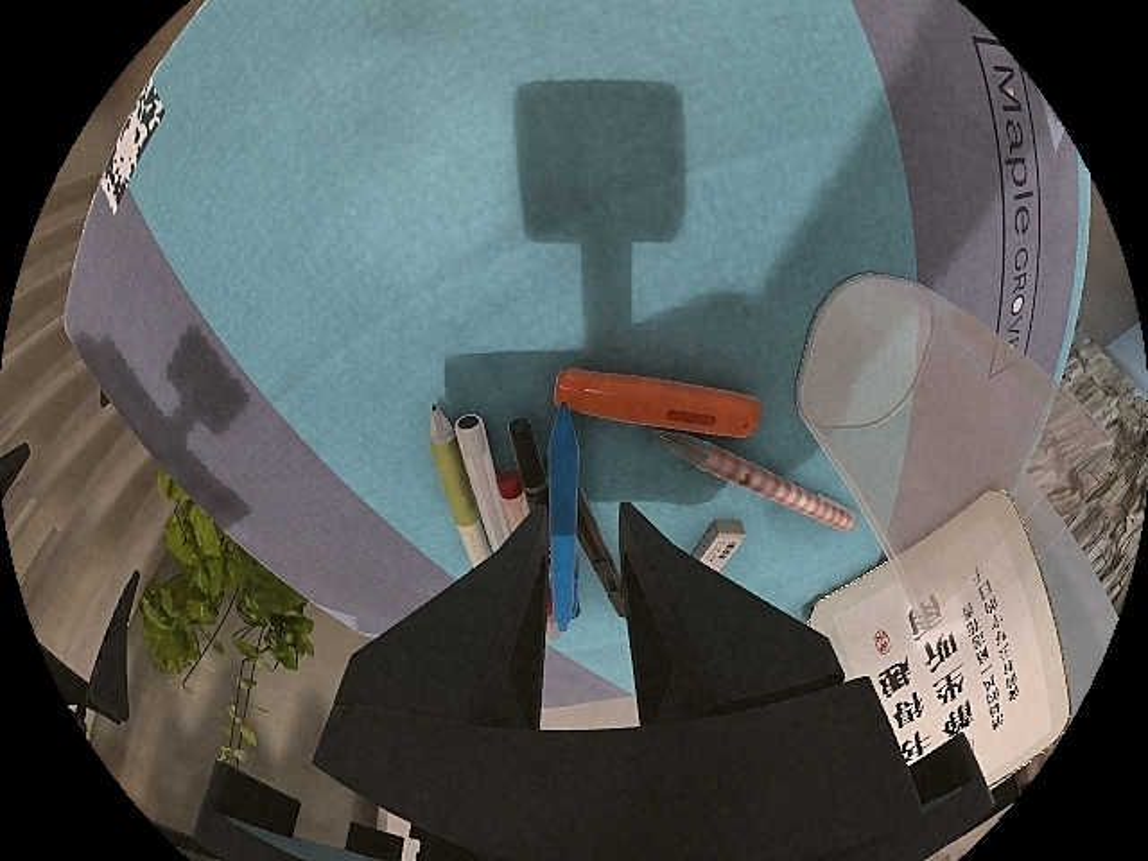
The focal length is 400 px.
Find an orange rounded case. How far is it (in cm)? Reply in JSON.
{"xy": [634, 399], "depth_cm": 12.2}
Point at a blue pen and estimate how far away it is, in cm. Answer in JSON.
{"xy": [564, 578], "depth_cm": 17.0}
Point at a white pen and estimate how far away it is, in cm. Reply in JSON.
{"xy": [483, 479], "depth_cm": 14.6}
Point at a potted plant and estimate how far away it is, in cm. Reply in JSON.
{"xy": [167, 605], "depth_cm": 29.7}
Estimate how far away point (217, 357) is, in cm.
11.9
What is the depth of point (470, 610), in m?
0.056
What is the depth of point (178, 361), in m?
0.118
